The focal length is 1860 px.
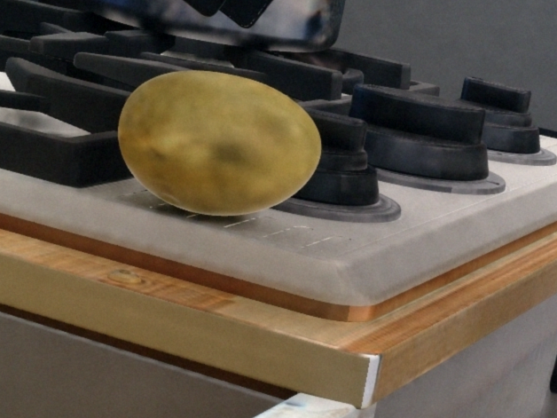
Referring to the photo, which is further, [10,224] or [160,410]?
[10,224]

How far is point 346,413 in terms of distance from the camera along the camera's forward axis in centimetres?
37.9

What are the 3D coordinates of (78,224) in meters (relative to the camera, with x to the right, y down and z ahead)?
(-0.046, 0.003, 0.426)

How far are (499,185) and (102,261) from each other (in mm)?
158

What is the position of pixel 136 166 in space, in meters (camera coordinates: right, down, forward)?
(-0.032, -0.010, 0.423)

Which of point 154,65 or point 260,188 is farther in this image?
point 154,65

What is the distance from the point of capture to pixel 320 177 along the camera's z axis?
0.459m

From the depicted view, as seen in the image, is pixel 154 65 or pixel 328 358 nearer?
pixel 328 358

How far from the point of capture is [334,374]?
384 millimetres

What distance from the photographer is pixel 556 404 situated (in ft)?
2.073

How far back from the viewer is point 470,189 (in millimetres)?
525

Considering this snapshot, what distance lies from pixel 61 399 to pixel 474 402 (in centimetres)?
18.1

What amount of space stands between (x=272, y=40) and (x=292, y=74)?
1.7cm

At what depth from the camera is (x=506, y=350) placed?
1.871 ft

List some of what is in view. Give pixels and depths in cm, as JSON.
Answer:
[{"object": "stove knob", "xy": [455, 131], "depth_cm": 53.7}, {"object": "yellow potato", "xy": [180, 155], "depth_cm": 41.5}]

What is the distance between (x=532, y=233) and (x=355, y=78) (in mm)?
121

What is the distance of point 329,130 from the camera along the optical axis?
0.469 m

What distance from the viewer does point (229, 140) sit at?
41.3 centimetres
